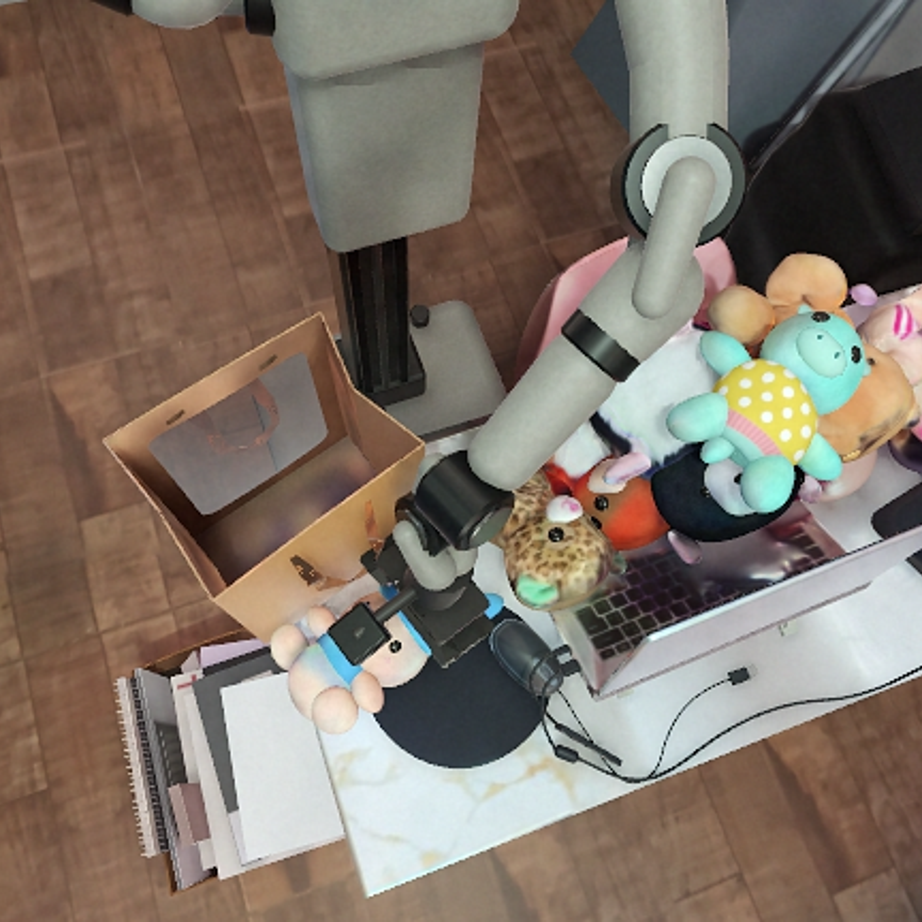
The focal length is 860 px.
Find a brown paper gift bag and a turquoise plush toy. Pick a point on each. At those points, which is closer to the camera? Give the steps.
Brown paper gift bag: at (233, 436), depth ≈ 83.4 cm
Turquoise plush toy: at (737, 425), depth ≈ 75.4 cm
Comparison: 75.4 < 83.4
Closer: turquoise plush toy
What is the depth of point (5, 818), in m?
1.548
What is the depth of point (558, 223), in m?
2.072
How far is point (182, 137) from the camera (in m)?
2.071
